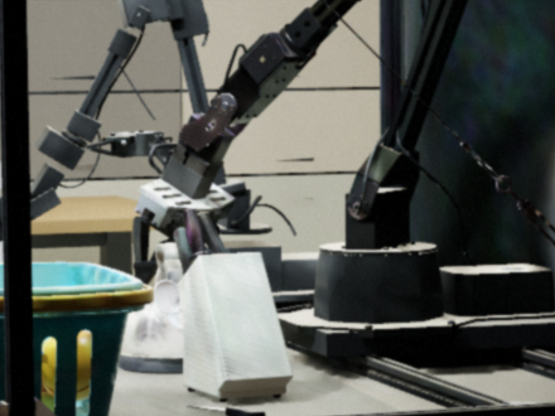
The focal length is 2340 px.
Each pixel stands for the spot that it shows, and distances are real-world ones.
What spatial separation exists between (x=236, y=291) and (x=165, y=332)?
0.180 meters

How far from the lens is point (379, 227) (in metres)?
2.415

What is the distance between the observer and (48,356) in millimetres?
2054

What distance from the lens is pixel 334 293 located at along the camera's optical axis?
241.1 centimetres

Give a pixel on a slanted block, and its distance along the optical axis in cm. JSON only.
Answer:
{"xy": [220, 304], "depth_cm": 221.9}

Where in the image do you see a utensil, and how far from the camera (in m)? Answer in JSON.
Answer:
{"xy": [231, 411], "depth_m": 2.107}

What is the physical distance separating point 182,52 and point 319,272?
0.569m

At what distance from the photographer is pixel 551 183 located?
2466 millimetres

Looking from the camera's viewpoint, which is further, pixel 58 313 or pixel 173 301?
pixel 173 301

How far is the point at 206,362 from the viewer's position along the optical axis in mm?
2220

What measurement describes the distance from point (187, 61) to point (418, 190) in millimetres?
378

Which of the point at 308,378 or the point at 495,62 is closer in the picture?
the point at 308,378

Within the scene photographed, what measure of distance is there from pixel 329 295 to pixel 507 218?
0.259 m

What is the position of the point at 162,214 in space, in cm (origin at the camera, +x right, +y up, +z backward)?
(-12.2, -0.7, -248.1)

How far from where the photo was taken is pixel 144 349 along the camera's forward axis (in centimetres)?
239.4

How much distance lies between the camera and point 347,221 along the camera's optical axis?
95.24 inches

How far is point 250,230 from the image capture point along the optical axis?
9.525ft

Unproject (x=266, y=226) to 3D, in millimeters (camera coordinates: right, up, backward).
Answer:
(-13, -23, -2946)
